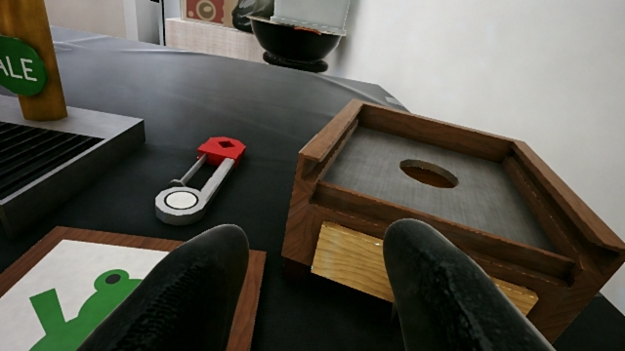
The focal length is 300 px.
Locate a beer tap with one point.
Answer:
[20,125]

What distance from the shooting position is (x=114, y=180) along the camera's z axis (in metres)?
0.25

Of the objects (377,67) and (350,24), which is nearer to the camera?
(377,67)

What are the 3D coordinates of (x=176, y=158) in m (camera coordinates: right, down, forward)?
(-0.135, -0.017, 0.301)

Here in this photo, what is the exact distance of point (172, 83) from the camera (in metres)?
0.53

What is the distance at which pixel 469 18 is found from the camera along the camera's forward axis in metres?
0.50

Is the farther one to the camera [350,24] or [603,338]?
[350,24]

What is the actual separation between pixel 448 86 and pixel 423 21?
208 millimetres

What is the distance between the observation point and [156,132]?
34.5cm

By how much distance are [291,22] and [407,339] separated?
1257 millimetres

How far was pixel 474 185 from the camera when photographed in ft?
0.66

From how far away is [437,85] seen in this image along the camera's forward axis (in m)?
0.58

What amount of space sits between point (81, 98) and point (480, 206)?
1.525 feet

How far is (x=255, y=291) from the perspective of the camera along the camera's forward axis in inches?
6.77

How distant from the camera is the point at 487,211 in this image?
17.3cm

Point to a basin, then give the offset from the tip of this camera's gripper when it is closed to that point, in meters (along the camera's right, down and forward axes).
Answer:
(293, 42), offset (-0.074, -0.536, 1.091)

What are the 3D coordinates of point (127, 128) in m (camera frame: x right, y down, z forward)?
(-0.172, -0.044, 0.282)

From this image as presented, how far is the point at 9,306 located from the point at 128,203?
9.7 centimetres

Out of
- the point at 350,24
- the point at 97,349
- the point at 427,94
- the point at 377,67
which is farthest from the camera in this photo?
the point at 350,24
